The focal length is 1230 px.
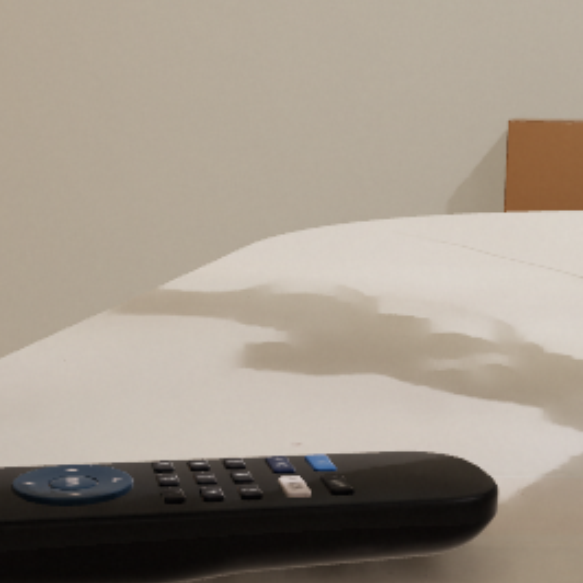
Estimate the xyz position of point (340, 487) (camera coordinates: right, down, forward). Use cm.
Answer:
(1.1, 4.4, 27.4)

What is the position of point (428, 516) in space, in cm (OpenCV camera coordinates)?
(3.0, 5.0, 27.0)

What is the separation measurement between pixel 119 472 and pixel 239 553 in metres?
0.037

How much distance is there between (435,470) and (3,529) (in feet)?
0.335

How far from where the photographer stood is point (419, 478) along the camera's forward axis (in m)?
0.285

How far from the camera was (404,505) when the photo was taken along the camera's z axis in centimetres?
26.9

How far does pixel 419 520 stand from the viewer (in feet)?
0.886

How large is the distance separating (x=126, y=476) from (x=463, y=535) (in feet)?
0.255

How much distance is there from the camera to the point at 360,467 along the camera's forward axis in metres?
0.293

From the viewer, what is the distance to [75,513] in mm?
258

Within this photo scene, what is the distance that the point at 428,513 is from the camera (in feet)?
0.887

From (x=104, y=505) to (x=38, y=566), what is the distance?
0.019 meters

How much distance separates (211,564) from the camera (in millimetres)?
264

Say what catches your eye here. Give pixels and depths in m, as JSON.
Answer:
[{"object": "black remote control", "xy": [66, 533], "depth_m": 0.254}]

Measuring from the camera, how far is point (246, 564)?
26.7cm
